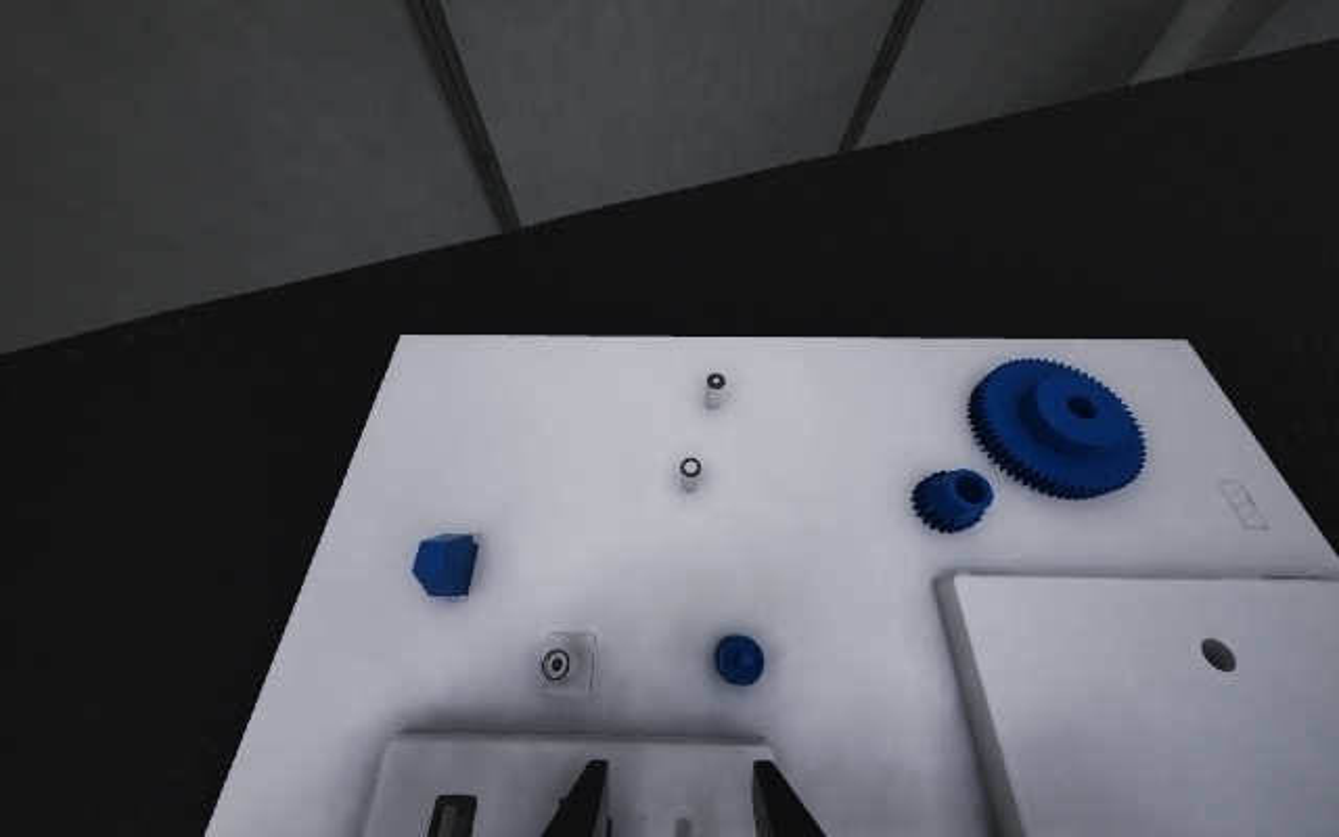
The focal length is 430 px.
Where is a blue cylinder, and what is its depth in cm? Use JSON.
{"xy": [731, 664], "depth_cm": 13.3}
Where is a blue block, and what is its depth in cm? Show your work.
Position in the image: (452, 563)
Edge pixels: (445, 534), (445, 596)
Size in pixels = 596 - 534 = 62 px
Real size ≈ 2.0 cm
Depth = focal length · real size / size in pixels = 430 · 2.0 / 62 = 13.9 cm
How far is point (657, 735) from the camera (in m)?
0.136
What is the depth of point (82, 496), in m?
0.182
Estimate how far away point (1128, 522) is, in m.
0.166
